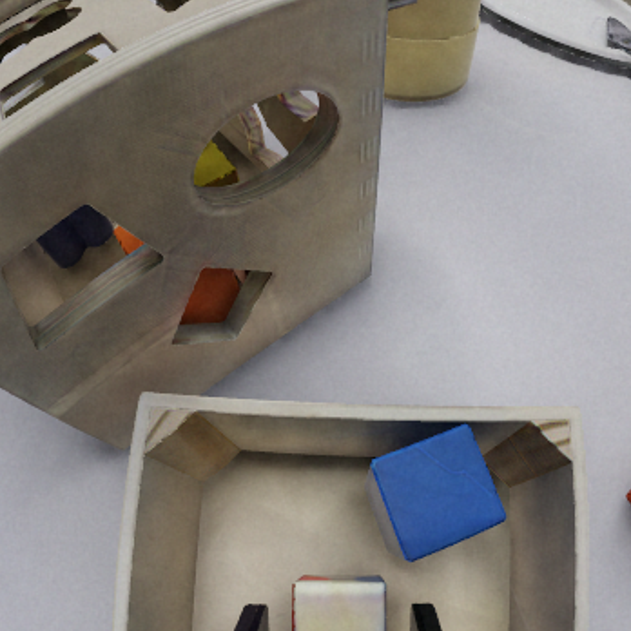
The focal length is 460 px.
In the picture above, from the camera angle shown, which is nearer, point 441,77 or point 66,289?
point 66,289

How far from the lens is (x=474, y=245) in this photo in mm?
218

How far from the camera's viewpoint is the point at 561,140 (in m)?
0.254

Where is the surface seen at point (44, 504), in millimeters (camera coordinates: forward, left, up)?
(171, 125, -85)

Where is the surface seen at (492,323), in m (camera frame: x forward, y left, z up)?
(0.197, -0.080, -0.003)

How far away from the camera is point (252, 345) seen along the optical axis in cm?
18.8

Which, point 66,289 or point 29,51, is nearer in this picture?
point 29,51

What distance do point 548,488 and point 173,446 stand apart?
0.117 m

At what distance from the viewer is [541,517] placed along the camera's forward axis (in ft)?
0.409

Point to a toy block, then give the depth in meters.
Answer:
[336,617], 0.118 meters

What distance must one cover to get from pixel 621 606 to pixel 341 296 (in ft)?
0.621

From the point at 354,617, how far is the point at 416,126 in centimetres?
26.0

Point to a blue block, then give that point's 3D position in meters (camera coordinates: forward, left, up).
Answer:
(405, 501), at (0.108, -0.023, -0.047)

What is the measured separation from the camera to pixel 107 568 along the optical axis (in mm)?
158

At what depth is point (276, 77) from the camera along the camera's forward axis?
0.317 ft

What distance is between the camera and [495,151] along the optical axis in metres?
0.249

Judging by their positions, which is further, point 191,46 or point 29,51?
point 29,51

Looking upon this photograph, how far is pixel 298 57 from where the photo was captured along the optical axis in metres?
0.095

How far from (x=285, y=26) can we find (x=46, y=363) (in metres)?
0.107
